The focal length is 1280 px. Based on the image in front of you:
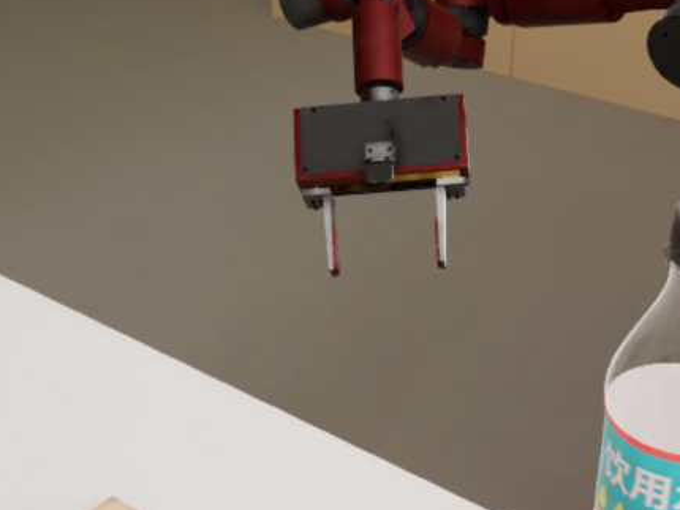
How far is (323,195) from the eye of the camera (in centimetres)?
118.0

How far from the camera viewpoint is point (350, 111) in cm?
119.6

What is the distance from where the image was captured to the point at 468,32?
59.89 inches

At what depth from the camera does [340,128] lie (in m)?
1.19

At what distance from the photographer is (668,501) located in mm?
464

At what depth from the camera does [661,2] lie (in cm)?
133.5

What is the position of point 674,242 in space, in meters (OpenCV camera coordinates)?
(0.115, -0.004, 0.440)

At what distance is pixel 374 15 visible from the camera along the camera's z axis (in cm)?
122.0

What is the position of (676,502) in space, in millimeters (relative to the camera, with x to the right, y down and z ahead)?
(123, 91, 464)

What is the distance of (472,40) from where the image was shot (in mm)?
1518

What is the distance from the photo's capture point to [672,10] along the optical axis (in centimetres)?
118.9
